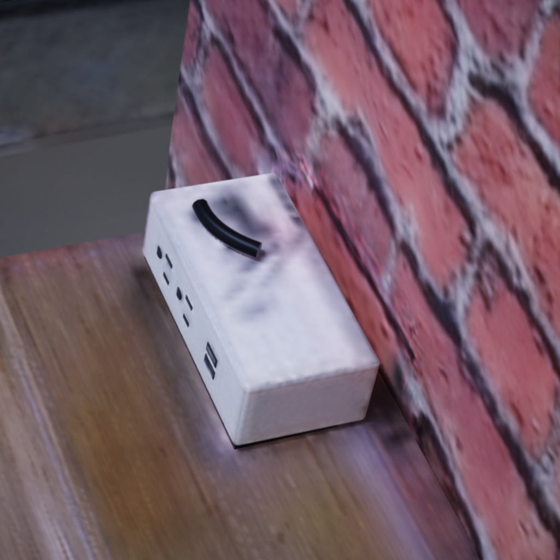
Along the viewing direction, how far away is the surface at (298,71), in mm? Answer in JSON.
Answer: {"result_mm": 1132}
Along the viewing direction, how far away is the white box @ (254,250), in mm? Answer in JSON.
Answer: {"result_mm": 1062}
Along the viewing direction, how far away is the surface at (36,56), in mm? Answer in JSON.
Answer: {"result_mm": 2549}
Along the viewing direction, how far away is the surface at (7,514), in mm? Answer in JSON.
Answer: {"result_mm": 997}
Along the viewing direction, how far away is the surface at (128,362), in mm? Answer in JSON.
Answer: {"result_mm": 1072}
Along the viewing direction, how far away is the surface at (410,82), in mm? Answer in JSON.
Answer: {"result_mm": 1001}
